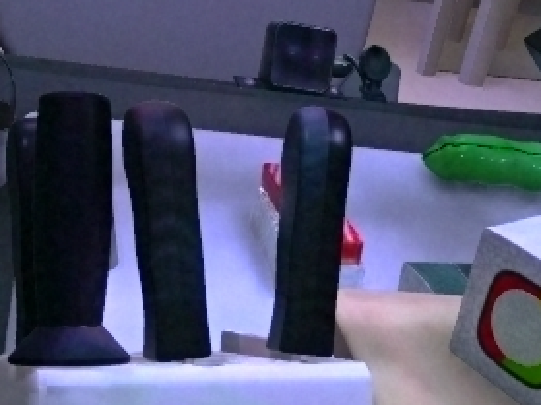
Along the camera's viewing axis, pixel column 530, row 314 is two hundred fifty-two millimetres out.
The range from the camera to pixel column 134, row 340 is four hundred thirty-four millimetres.
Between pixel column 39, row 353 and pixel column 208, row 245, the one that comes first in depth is pixel column 39, row 353.
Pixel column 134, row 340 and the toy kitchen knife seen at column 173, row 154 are two hundred thirty millimetres apart.
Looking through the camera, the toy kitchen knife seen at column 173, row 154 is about two hundred seventeen millimetres away.
